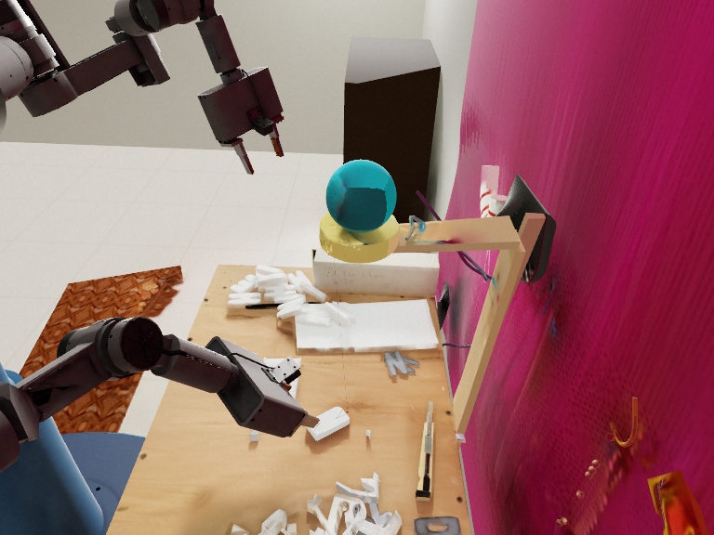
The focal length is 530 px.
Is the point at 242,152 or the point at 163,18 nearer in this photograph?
the point at 163,18

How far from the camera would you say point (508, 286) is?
67.5cm

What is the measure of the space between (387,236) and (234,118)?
0.444 meters

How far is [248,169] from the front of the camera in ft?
3.232

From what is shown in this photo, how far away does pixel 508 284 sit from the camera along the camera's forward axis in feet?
2.210

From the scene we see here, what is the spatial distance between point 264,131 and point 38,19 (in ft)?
1.388

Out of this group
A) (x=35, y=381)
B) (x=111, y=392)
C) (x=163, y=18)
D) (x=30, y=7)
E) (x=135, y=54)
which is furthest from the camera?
(x=111, y=392)

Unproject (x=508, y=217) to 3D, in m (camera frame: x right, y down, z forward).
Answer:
(0.197, -0.065, 0.690)

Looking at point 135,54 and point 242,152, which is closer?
point 242,152

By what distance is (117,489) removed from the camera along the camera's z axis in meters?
1.144

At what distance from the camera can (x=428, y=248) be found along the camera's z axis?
2.149 feet

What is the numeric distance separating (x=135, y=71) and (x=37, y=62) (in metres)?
0.234

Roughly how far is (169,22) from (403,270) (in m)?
0.613

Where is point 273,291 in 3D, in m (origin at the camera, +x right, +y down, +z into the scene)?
(-0.175, 0.050, 1.112)

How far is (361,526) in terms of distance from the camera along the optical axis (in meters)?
0.694

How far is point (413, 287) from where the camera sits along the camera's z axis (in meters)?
1.121

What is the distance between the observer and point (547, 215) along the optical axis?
2.415 feet
